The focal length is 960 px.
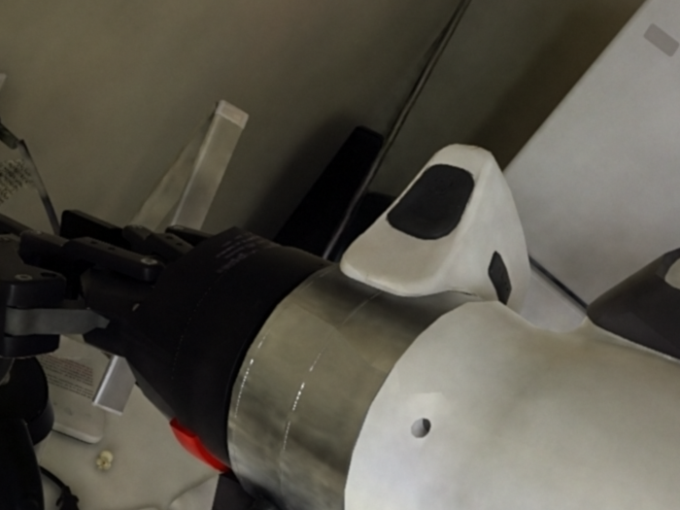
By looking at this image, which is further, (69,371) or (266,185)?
(266,185)

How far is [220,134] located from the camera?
946mm

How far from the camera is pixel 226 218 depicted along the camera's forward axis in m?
2.07

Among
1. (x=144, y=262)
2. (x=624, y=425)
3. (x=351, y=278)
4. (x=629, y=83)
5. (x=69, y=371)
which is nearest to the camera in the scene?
(x=624, y=425)

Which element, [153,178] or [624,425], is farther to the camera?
[153,178]

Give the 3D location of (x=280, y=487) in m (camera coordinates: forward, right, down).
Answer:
(0.270, -0.017, 0.066)

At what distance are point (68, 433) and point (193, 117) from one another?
645 millimetres

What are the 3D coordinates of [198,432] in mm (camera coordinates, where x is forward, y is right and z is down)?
(303, -45, 57)

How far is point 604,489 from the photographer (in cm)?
21.1

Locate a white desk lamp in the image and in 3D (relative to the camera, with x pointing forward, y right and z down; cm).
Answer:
[197,163], at (93.6, -13.9, -8.9)

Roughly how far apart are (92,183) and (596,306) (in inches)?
46.66

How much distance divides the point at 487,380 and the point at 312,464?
0.05 m

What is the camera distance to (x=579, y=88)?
1.50 metres

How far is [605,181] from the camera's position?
1.51 metres

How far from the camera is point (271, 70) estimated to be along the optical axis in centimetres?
165.1

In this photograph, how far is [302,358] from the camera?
0.27m

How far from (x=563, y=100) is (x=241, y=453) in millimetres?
1324

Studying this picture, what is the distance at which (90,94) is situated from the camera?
1.19 meters
